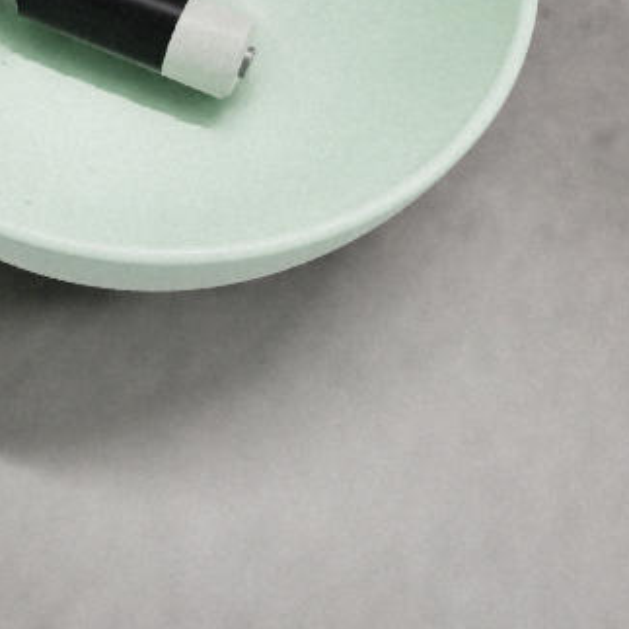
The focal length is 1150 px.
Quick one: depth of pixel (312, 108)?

22.2 cm

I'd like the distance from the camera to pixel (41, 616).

18.6 cm

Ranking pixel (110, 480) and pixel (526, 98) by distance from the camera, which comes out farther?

pixel (526, 98)

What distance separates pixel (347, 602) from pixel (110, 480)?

4.4 cm

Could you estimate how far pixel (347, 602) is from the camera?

19.7 cm

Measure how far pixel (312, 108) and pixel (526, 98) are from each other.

4.9 cm

